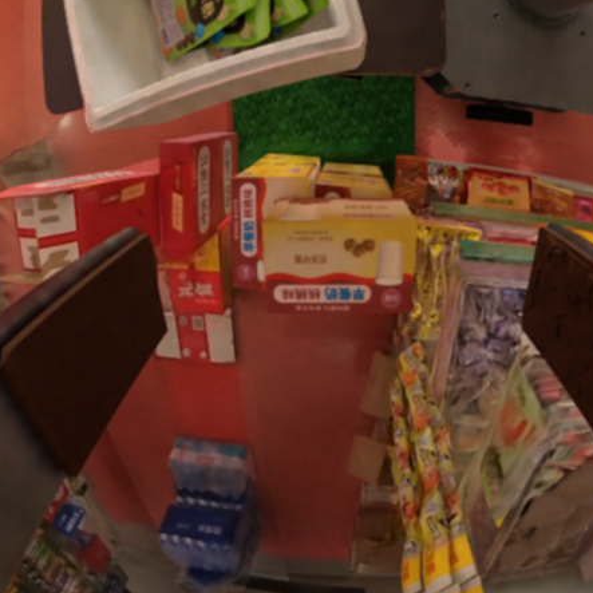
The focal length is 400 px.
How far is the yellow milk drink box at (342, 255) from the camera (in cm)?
70.9
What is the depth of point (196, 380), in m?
1.591
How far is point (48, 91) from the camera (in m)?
0.458
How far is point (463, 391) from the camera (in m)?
0.532
